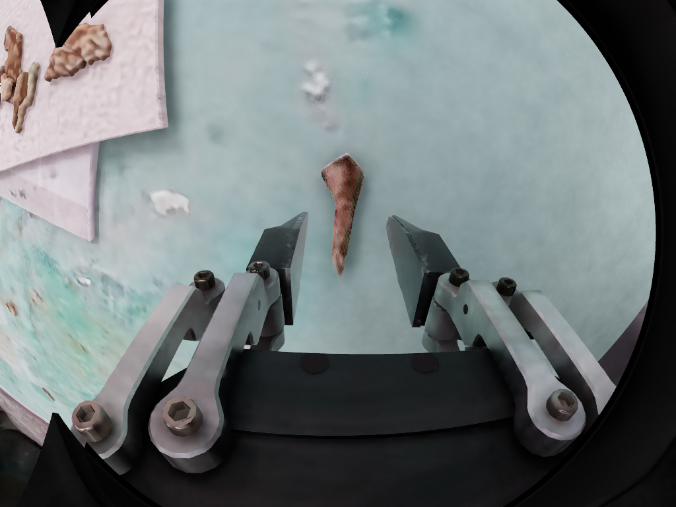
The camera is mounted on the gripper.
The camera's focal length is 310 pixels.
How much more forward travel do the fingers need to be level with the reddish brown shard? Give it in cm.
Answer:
2.2 cm along the approach axis.
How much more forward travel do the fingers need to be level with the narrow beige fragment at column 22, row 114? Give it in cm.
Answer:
1.6 cm along the approach axis.
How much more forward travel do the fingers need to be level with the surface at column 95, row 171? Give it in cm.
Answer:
3.1 cm along the approach axis.
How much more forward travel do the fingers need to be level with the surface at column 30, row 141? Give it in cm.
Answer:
1.9 cm along the approach axis.
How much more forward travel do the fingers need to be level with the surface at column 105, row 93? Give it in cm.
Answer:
1.9 cm along the approach axis.
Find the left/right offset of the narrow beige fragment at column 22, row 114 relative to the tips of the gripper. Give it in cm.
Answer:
About 21.7 cm to the left, I think.
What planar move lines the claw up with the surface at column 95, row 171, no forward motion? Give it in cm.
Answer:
Move 16.2 cm to the left and 2.8 cm up.
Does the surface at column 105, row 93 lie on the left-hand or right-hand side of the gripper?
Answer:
Left, judging by the image.
